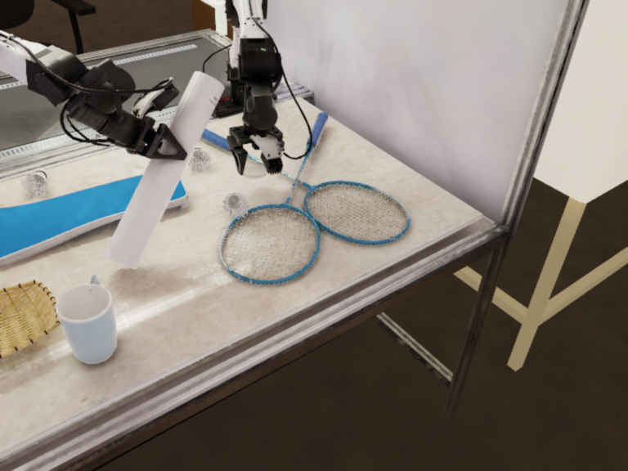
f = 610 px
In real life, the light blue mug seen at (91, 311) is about 0.127 m long.
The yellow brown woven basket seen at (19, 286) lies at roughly 1.064 m from the camera.
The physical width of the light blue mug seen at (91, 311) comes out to 0.081 m.
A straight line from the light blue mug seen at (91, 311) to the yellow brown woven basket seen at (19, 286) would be 0.164 m long.
